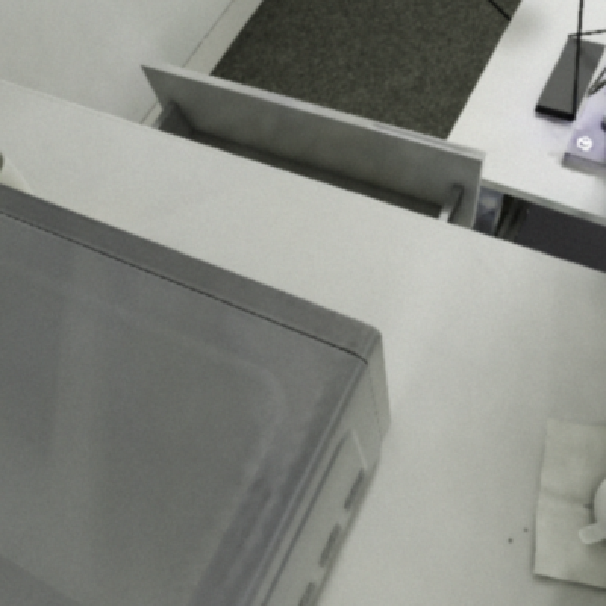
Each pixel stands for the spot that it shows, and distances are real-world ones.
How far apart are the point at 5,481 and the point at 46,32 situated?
4.923 feet

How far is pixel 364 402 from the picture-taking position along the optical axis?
0.43m

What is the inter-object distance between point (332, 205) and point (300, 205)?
4.1 cm

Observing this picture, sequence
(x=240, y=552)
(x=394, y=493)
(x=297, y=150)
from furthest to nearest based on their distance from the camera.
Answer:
(x=297, y=150), (x=394, y=493), (x=240, y=552)

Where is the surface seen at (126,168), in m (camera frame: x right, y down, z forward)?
(-0.243, -0.185, 0.842)

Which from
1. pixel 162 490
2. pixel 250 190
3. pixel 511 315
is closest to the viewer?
pixel 162 490

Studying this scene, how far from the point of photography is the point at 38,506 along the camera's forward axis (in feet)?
1.23

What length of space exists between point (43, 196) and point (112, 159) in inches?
4.21

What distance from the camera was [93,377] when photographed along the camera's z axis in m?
0.41

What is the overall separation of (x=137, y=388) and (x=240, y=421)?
77mm

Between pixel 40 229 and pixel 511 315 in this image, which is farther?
pixel 511 315

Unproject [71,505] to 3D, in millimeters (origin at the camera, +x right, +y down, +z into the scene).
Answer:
(-143, 125, 372)

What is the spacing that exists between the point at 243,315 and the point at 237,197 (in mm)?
404

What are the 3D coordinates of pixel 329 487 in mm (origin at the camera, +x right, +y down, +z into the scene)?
(19, 128, 411)

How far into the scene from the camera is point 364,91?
6.737ft

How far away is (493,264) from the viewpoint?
685mm

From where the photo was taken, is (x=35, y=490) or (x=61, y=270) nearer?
(x=35, y=490)

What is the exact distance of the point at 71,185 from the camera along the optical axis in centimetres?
84.4

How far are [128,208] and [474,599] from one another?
2.042 ft

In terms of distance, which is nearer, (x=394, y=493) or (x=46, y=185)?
(x=394, y=493)

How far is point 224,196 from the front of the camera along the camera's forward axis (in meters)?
0.79

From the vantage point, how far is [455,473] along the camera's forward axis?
58.7 centimetres

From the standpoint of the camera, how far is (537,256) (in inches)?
26.79
